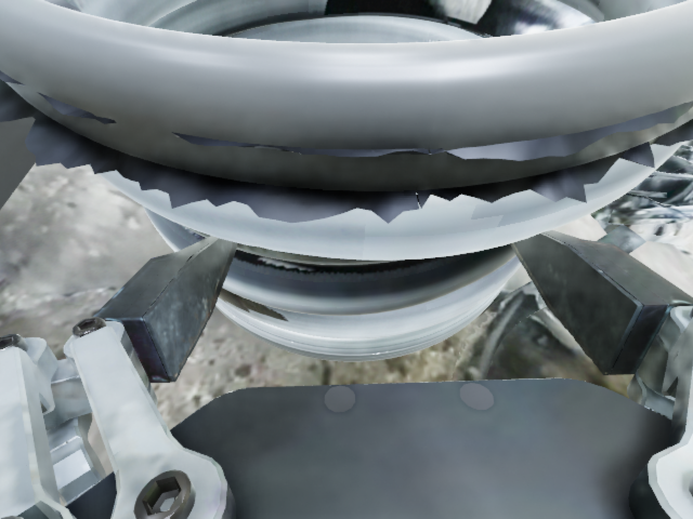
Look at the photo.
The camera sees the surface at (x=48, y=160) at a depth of 0.07 m.
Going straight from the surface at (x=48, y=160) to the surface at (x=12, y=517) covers 0.07 m.
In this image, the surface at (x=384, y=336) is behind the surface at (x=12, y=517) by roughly 0.16 m.
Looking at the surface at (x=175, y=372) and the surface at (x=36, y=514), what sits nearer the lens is the surface at (x=36, y=514).
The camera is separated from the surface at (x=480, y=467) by 0.04 m.
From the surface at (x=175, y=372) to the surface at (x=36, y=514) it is 0.05 m.
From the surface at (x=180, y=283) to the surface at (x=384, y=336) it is 0.13 m.
